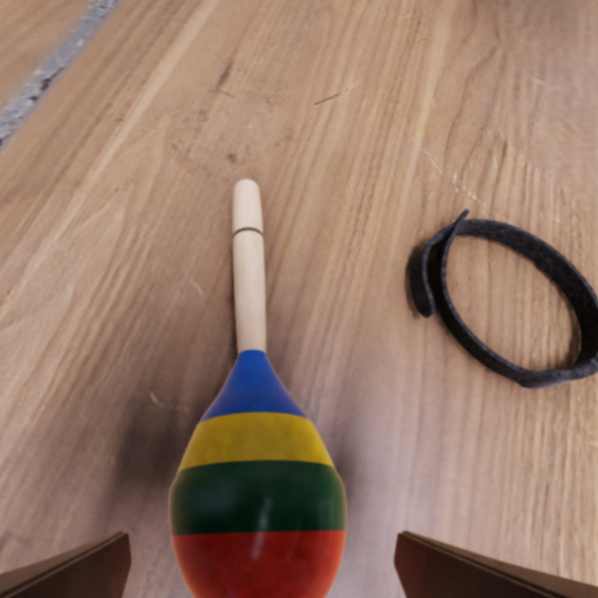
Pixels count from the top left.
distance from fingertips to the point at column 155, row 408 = 8 cm
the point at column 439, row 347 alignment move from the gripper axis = right: 9 cm, then up: 2 cm
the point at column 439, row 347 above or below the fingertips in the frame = above
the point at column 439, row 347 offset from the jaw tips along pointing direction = 8 cm
